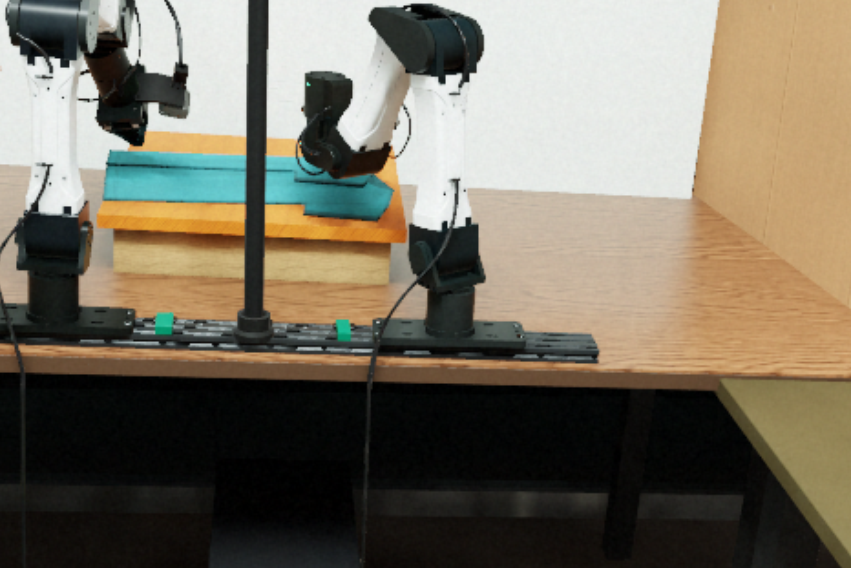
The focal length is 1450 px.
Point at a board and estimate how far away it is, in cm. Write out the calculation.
Location: (152, 225)
Edge pixels: (169, 275), (171, 203)
Size in pixels = √((171 - 169)² + (275 - 203)²) = 72 px
True size ≈ 10.4 cm
Depth = focal length · true size / size in pixels = 1450 · 10.4 / 72 = 209.4 cm
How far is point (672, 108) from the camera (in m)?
2.633
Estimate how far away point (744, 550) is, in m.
2.101
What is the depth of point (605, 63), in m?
2.588
